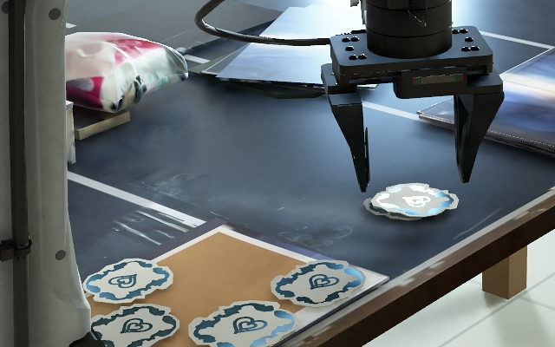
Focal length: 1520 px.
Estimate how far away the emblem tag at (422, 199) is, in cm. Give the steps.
Real span ≈ 6.1 cm
Edge pixels: (371, 199), (458, 199)
Apparent span = 458 − 371 = 87 px
Distance = focal length × real span ÷ apparent span = 1520 × 6.1 ÷ 87 = 106.6 cm
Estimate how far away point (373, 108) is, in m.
1.247
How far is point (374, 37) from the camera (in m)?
1.001
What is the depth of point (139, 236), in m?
1.041
